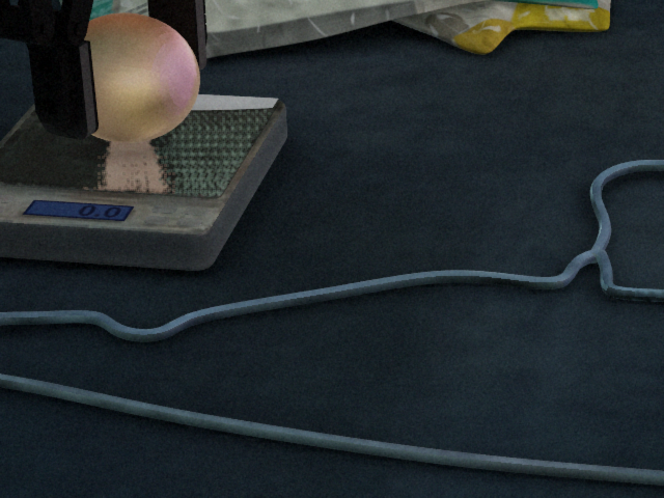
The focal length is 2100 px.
[request] Which is closest to the camera between the light blue clothes hanger at (606, 273) and point (120, 488)?
[reply] Point (120, 488)
[request] From where the camera sits, does point (626, 110) lie nearer than point (132, 283)? (Y/N)
[reply] N
[request] Find the distance between the plastic food bag at (470, 23) and the camera.
[reply] About 94 cm
[request] Say the depth of point (6, 85).
[reply] About 92 cm
